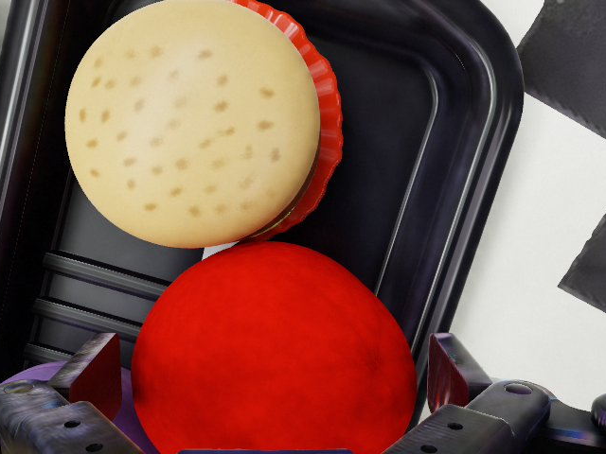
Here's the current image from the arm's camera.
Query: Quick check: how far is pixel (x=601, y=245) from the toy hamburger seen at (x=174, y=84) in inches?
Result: About 6in.
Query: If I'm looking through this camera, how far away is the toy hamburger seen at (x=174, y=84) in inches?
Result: About 6in.
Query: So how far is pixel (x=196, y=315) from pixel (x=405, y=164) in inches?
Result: About 4in.
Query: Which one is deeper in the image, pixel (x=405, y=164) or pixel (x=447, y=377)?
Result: Pixel (x=405, y=164).
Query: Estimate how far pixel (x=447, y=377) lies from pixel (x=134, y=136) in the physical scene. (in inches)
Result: About 4in.
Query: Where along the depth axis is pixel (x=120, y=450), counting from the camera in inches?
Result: About 3in.
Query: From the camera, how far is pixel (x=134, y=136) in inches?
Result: About 6in.
